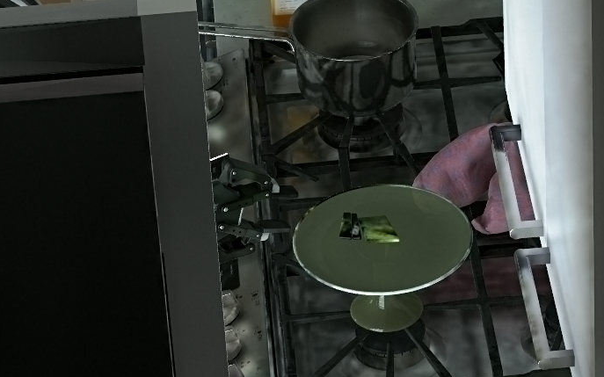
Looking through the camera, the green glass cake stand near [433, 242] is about 14 feet away.
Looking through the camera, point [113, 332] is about 11 feet away.
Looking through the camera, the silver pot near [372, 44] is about 16 feet away.
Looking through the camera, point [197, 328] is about 11 feet away.
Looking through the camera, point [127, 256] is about 11 feet away.
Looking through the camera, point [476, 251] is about 15 feet away.
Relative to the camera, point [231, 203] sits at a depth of 14 feet.
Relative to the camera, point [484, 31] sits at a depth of 16 feet.
